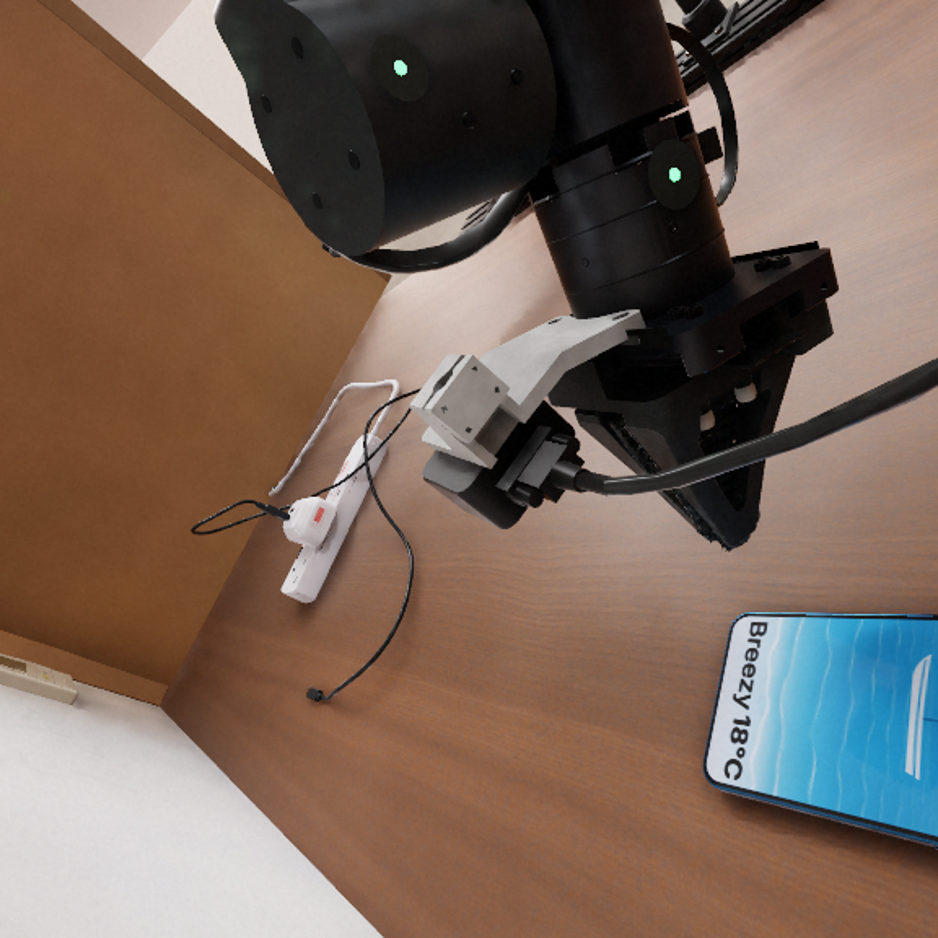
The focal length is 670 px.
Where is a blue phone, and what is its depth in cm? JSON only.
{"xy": [803, 699], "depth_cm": 26.1}
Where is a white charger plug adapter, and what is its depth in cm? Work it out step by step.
Pixel: (310, 513)
Edges: (298, 542), (319, 498)
Span in the image = √((319 - 298)² + (542 - 498)²) = 49 px
Real span ≈ 5.4 cm
Depth = focal length × real span / span in the image = 670 × 5.4 / 49 = 73.8 cm
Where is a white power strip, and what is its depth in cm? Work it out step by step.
Pixel: (302, 587)
Edges: (295, 599), (360, 469)
Span in the image = √((360 - 295)² + (599 - 469)²) = 145 px
Real span ≈ 16.2 cm
Depth = focal length × real span / span in the image = 670 × 16.2 / 145 = 74.9 cm
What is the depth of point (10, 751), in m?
0.481
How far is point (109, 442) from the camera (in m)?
1.006
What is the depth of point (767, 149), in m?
0.498
